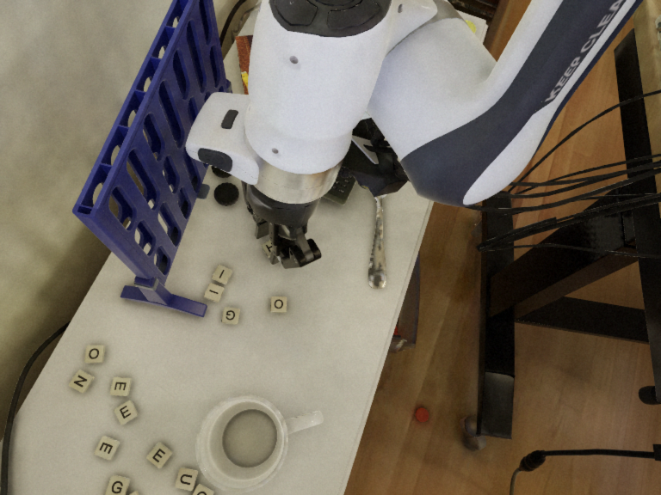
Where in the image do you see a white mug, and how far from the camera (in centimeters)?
(245, 443), 50.2 centimeters

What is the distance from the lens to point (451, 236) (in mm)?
1309

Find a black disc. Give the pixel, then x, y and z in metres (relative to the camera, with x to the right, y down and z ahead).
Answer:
(226,191), at (-0.136, -0.074, 0.607)

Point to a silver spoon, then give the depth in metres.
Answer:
[374,283], 0.582 metres

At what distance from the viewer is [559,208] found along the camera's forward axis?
4.510 ft

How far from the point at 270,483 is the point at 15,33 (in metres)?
0.493

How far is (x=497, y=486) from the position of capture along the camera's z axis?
108.9cm

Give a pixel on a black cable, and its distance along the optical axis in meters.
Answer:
(23, 373), 0.506 meters

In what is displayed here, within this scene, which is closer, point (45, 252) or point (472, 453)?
point (45, 252)

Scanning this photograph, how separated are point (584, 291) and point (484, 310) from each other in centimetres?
38.6

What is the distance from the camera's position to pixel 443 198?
0.333 m

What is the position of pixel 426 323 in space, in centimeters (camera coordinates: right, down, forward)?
(25.2, 20.0, 121.3)

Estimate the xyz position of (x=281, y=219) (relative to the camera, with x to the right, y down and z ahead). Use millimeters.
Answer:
(-47, -27, 438)

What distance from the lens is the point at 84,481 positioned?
1.575ft

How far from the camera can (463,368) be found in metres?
1.180

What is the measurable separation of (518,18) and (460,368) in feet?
4.121

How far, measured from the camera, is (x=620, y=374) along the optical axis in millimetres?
1213

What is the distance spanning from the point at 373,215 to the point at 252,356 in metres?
0.240

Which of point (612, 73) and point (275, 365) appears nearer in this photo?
point (275, 365)

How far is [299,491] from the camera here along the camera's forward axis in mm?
495

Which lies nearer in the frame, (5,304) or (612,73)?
(5,304)
